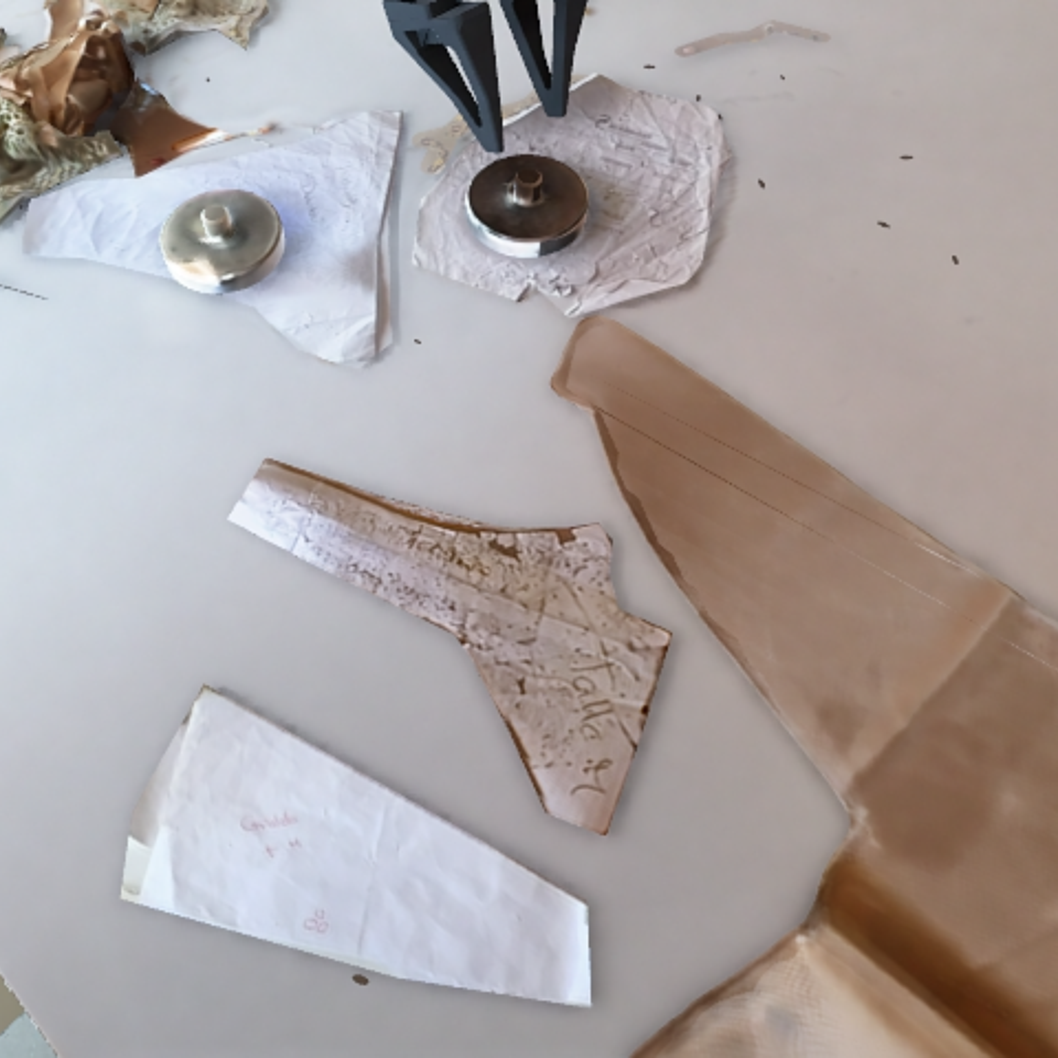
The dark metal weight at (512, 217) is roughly 6.8 cm across.
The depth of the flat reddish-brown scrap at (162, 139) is 57.3 cm.
